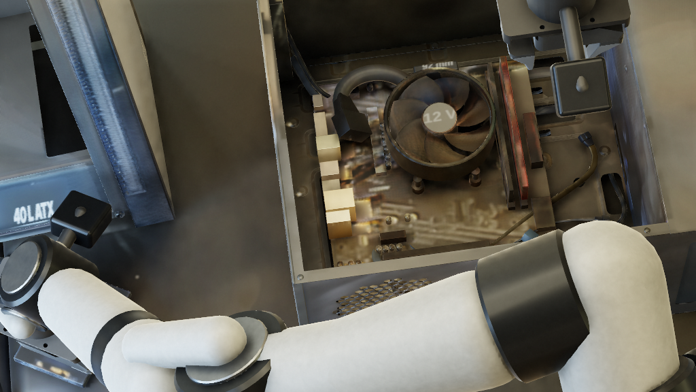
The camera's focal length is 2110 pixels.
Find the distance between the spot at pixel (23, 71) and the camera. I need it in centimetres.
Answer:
195 centimetres.
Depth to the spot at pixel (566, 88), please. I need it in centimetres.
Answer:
163 centimetres.
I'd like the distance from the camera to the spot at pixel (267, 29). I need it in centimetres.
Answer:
185 centimetres.
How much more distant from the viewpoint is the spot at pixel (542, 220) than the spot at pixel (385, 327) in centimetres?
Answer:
54 centimetres.
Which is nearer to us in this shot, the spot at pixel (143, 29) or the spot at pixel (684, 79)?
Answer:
The spot at pixel (684, 79).
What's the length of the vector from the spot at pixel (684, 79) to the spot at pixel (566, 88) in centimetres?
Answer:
22 centimetres.
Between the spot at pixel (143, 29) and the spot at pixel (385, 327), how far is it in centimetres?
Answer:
78 centimetres.
